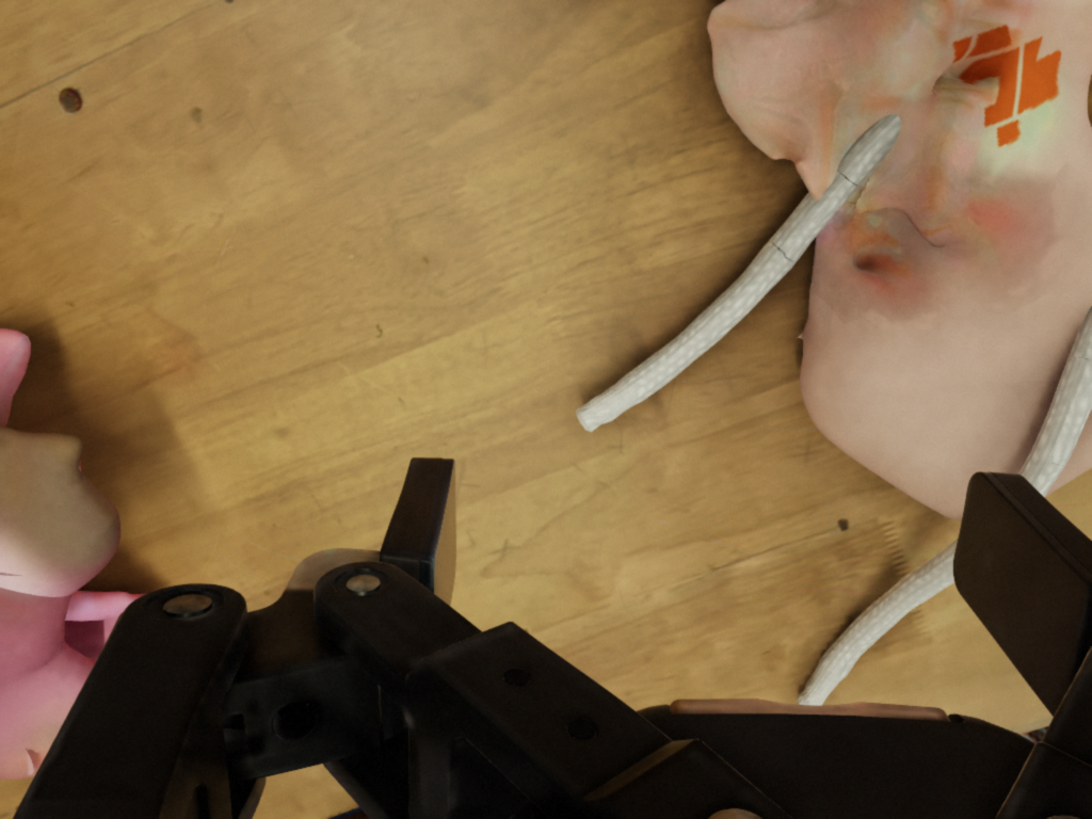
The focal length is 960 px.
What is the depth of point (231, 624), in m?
0.10
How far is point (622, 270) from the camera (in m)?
0.40
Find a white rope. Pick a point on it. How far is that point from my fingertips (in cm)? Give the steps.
Where the fingertips would meet: at (698, 481), depth: about 17.3 cm
White rope: at (657, 365), depth: about 39.1 cm
Forward = object depth - fingertip depth = 39.1 - 17.3 = 21.8 cm
Right of the fingertips: about 1.8 cm
Down from the fingertips: about -3.1 cm
Straight-line distance = sqrt(forward^2 + right^2 + down^2) = sqrt(21.8^2 + 1.8^2 + (-3.1)^2) = 22.1 cm
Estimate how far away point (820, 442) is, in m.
0.42
